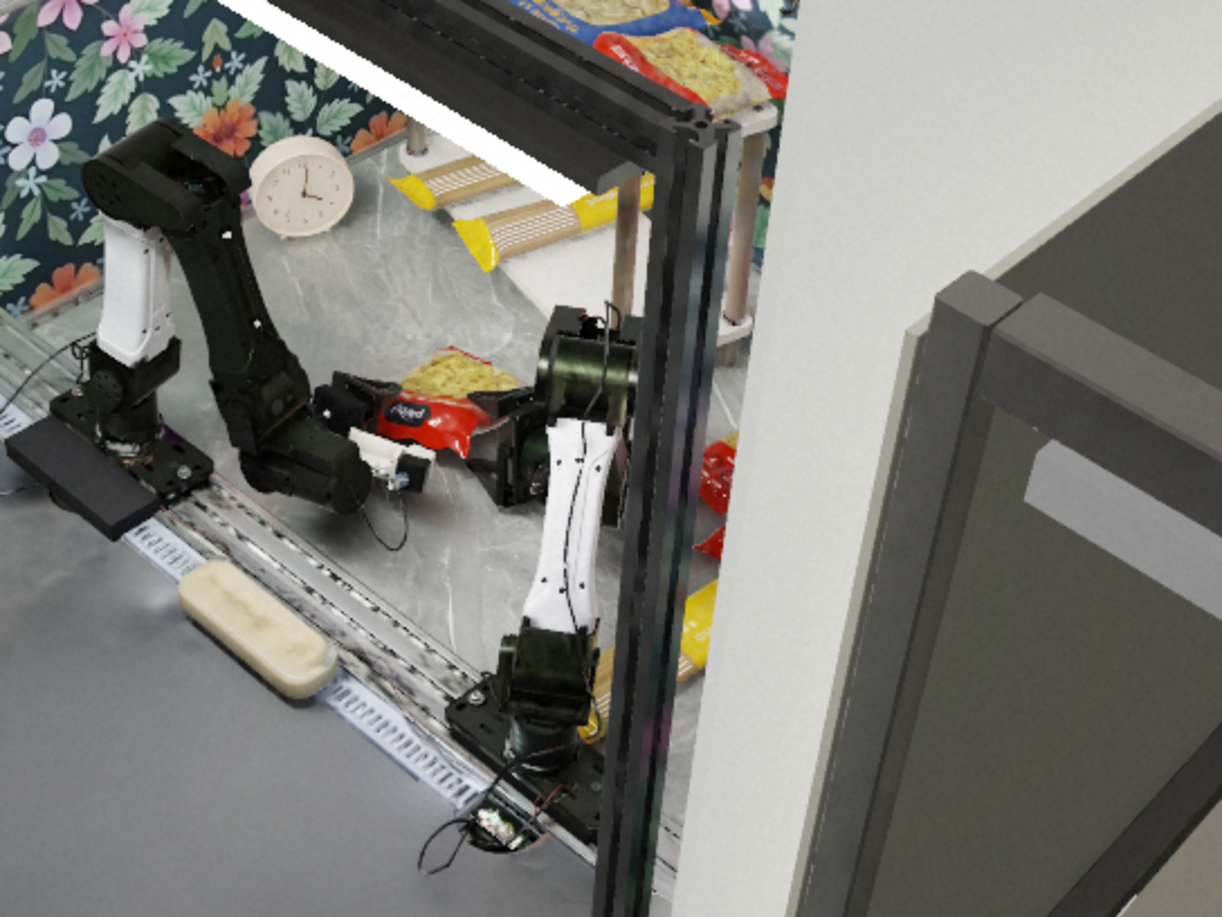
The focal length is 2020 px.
- How wide does the hand have to open to take the beige case? (in meters) Format: JSON
- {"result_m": 0.07}
- Ignore everything else; how wide is the round cream clock? (in meters) Format: JSON
- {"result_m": 0.12}
- Checking: how far is the round cream clock at pixel <299, 169> from the beige case at pixel <214, 596>? (in meters) Format: JSON
- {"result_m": 0.65}
